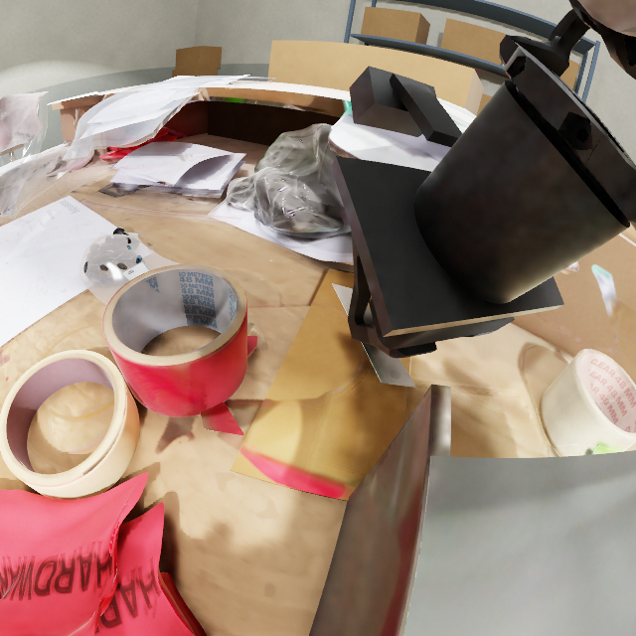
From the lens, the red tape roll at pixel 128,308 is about 18.2cm away.
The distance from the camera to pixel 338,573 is 10.3cm.
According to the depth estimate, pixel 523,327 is 28.7cm from the camera.
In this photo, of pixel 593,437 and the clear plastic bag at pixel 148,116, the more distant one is the clear plastic bag at pixel 148,116.
